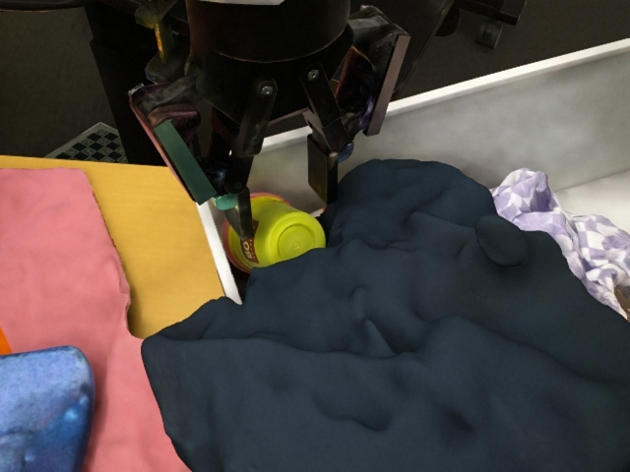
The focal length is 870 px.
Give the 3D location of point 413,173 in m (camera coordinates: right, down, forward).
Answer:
(0.059, -0.037, 0.518)

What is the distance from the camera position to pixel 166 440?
0.567m

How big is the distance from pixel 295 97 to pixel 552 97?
217 mm

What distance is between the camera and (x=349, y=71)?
0.463 m

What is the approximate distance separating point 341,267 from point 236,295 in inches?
2.30

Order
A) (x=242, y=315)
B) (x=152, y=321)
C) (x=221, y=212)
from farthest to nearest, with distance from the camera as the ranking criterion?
(x=152, y=321)
(x=221, y=212)
(x=242, y=315)

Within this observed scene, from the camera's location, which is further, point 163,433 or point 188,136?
point 163,433

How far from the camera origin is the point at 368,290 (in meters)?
0.453

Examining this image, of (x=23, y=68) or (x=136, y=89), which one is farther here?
(x=23, y=68)

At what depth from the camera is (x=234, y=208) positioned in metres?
0.461

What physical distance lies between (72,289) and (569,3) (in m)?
1.463

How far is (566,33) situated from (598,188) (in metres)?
1.173

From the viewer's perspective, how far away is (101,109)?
1.649 meters

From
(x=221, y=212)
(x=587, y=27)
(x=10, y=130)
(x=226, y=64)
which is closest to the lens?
(x=226, y=64)

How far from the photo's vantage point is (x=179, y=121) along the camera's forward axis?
39.1 cm

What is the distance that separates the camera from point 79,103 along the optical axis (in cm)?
165.5

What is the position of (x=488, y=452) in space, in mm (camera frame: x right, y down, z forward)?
(82, 102, 408)

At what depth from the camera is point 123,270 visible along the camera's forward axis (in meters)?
0.637

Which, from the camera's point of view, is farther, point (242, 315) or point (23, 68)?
point (23, 68)

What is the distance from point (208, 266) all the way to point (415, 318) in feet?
0.798

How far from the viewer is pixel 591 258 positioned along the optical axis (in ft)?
1.828

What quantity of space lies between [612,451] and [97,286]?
0.382 metres

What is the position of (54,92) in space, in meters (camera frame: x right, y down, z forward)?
(-0.502, -0.276, 1.667)
